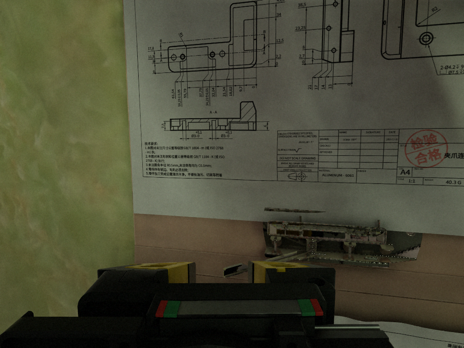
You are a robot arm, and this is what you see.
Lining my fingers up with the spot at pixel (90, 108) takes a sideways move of 10.5 cm to the left.
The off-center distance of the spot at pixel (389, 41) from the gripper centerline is 10.0 cm to the right.
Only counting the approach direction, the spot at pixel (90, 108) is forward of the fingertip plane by 7.9 cm.
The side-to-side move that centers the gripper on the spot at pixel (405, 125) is 11.1 cm to the right.
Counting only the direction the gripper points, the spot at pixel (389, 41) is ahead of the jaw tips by 2.4 cm.
